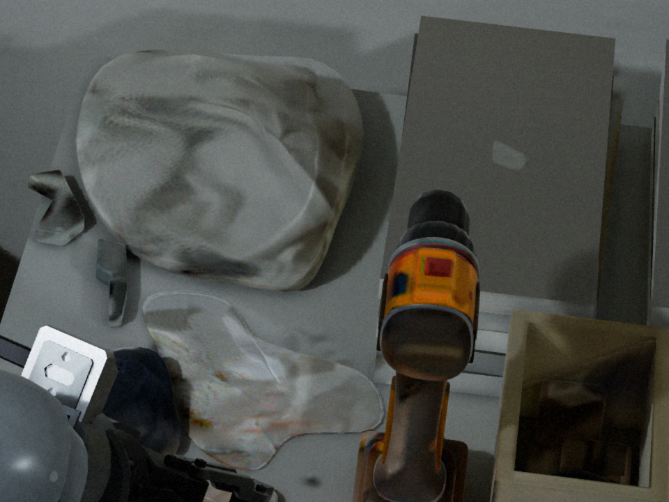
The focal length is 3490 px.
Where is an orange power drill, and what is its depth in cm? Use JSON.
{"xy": [412, 316], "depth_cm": 213.8}
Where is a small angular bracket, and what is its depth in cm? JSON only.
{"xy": [66, 222], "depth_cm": 253.1}
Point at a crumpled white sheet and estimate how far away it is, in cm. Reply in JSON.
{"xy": [217, 369], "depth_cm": 242.2}
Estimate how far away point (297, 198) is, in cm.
249.5
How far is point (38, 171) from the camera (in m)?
2.981
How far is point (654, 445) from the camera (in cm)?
225.7
